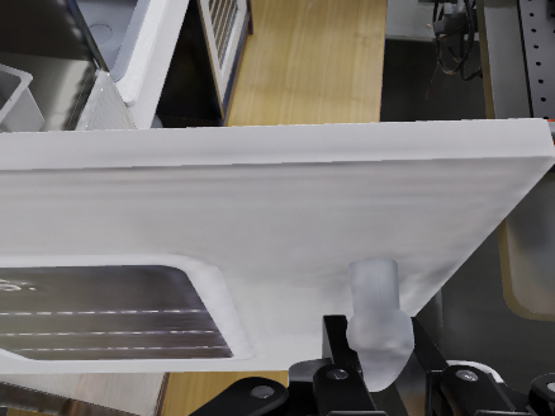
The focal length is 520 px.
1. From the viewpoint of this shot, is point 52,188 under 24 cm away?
Yes.
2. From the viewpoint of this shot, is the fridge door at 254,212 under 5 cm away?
No.
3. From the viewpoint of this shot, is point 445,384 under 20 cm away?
Yes.
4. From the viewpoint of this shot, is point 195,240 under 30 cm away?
Yes.
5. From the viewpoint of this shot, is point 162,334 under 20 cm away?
No.
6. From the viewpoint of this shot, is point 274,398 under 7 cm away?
No.
